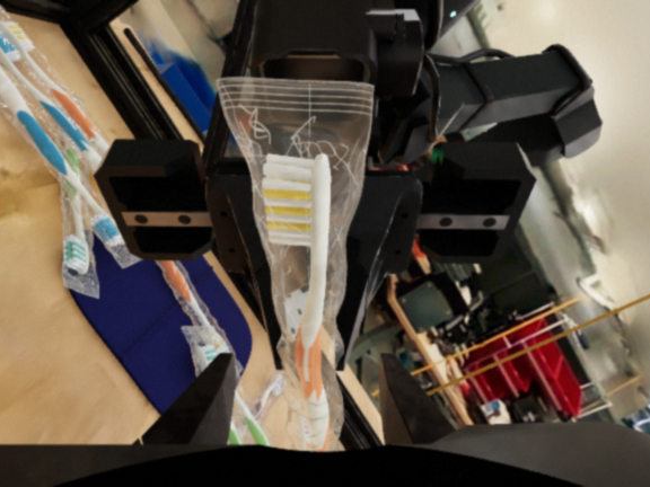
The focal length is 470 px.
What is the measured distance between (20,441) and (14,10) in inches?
14.89

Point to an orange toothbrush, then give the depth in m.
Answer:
(265,117), 0.095 m

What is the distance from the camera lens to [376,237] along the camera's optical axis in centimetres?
19.1

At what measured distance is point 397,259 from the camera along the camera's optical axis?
0.225m

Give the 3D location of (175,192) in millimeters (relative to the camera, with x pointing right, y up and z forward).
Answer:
(-70, 24, 223)

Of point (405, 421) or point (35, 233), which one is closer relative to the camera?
point (405, 421)

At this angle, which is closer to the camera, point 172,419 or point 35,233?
point 172,419

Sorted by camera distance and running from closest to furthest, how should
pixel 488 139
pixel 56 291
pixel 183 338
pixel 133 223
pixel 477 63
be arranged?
pixel 133 223 < pixel 56 291 < pixel 477 63 < pixel 183 338 < pixel 488 139

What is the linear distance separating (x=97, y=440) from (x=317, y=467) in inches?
12.84

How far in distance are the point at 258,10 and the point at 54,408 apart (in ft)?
0.805

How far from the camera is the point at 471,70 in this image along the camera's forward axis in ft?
1.177

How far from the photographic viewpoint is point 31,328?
0.286m

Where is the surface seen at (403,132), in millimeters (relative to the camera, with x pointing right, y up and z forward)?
(50, 71, 302)

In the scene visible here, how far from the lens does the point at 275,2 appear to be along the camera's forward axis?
0.177m

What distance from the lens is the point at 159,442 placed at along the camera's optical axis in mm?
92

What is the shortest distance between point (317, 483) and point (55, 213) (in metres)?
0.393

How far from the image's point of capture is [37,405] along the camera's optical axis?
266mm

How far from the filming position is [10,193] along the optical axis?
1.062 feet

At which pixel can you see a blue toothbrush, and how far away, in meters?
(5, 98), 0.343 meters
